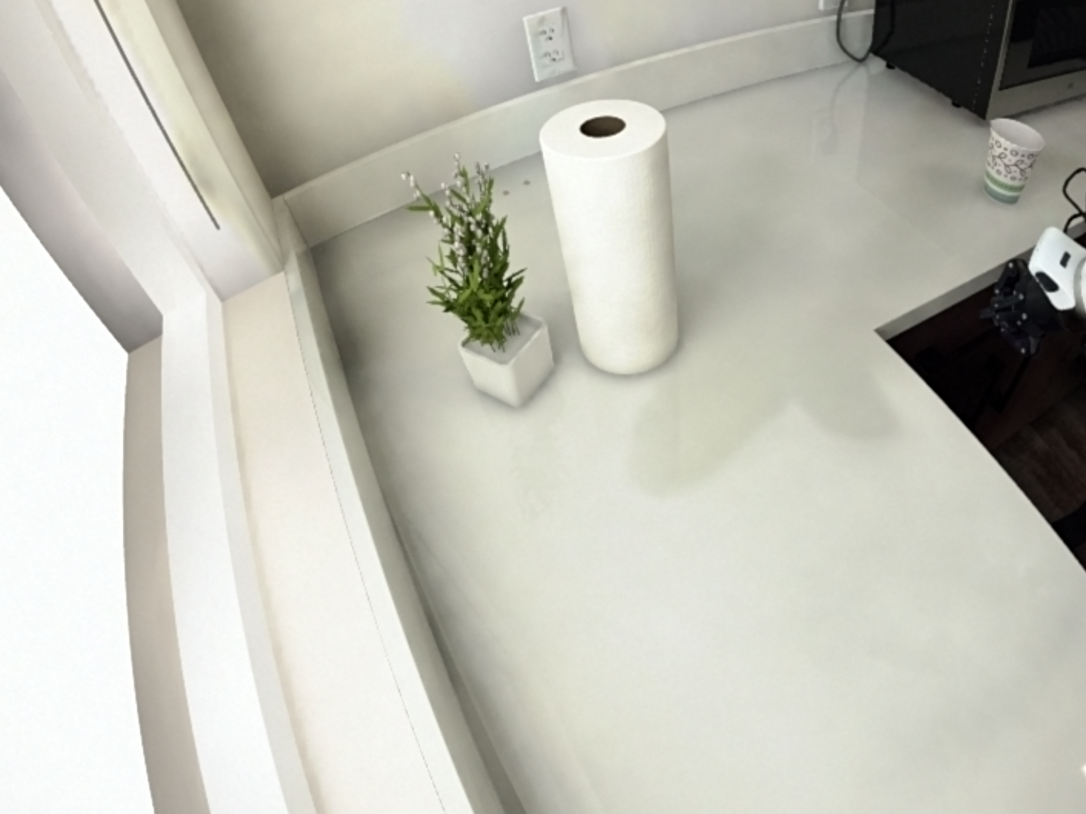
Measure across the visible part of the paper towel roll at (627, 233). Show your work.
Physical span ≈ 11.1 cm
Opposite edges: (561, 247), (673, 225)
Span in the image = √((673 − 561)² + (247 − 225)²) = 114 px
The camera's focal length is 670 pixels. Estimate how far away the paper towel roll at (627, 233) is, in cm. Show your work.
Depth = focal length × physical span / span in the image = 670 × 11.1 / 114 = 65.2 cm
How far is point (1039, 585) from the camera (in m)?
0.518
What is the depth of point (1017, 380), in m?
1.054
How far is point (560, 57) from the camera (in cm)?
95.3
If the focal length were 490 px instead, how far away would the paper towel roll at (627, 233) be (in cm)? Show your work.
Depth = focal length × physical span / span in the image = 490 × 11.1 / 114 = 47.7 cm
